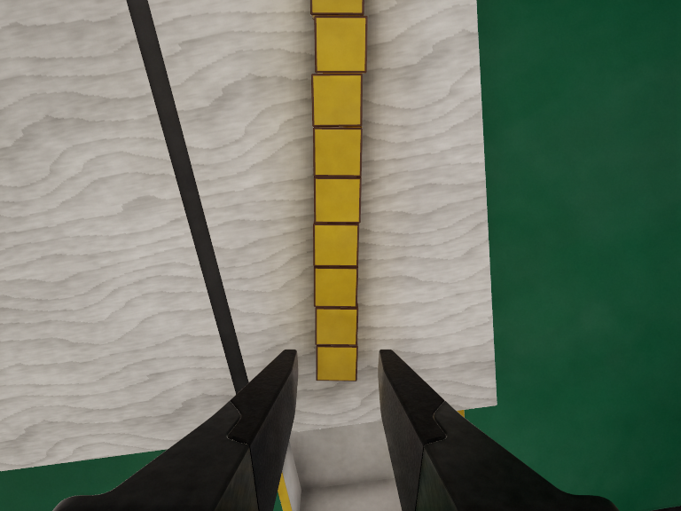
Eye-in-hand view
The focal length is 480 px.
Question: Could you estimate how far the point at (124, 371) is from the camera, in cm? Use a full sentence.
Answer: In this image, the depth of the point at (124, 371) is roughly 17.9 centimetres.

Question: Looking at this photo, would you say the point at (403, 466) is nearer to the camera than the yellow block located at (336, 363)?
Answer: Yes.

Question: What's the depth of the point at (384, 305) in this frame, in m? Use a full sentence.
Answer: The z-distance from the camera to the point at (384, 305) is 0.170 metres.

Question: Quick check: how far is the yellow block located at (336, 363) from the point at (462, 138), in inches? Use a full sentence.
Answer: Between the yellow block located at (336, 363) and the point at (462, 138), the distance is 3.3 inches.

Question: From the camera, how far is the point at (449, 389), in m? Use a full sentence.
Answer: Seen from the camera, the point at (449, 389) lies at a depth of 0.183 metres.

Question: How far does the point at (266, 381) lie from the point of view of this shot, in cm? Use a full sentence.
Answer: The depth of the point at (266, 381) is 12.5 centimetres.

